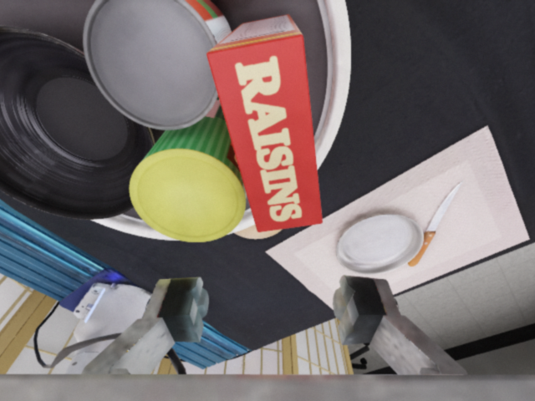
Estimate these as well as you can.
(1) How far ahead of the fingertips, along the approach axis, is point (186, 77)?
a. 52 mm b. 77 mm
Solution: b
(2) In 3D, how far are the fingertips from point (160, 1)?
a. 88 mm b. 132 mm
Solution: b
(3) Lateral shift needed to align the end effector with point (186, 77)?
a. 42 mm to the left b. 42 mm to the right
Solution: a
